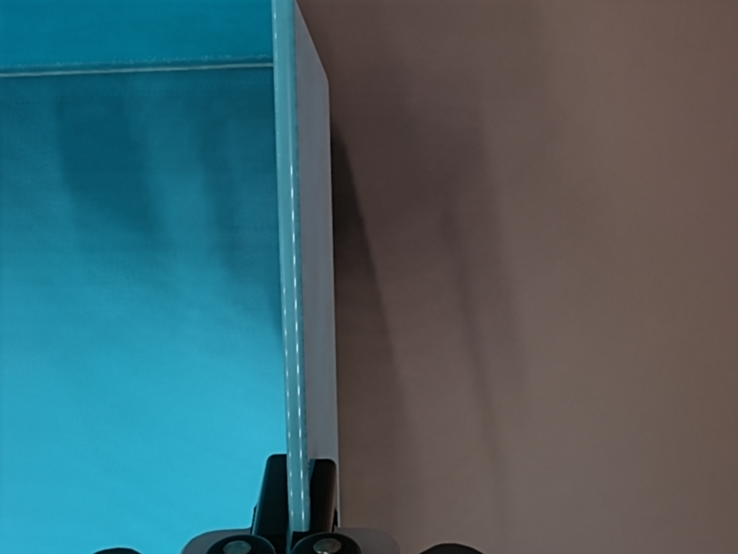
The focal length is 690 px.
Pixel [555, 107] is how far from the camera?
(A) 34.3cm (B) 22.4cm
(B) 22.4cm
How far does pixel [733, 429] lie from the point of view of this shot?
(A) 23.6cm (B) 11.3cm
(A) 23.6cm
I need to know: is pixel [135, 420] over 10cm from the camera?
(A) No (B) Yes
(B) Yes
